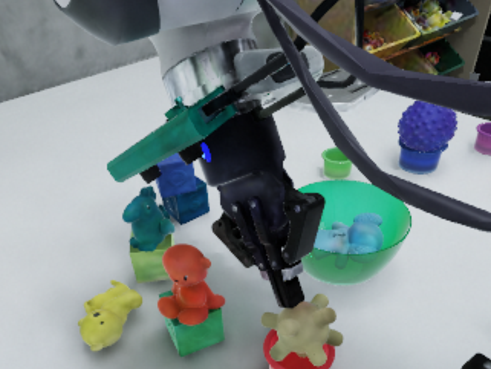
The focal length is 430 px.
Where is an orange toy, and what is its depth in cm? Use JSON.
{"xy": [193, 293], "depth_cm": 43.4}
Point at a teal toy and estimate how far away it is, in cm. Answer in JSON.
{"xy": [147, 233], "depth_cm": 53.3}
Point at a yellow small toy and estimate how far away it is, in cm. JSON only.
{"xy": [117, 310], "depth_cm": 50.4}
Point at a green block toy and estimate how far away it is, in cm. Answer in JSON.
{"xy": [199, 340], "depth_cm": 47.6}
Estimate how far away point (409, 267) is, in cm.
55.6
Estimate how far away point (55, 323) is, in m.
0.538
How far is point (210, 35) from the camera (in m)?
0.335
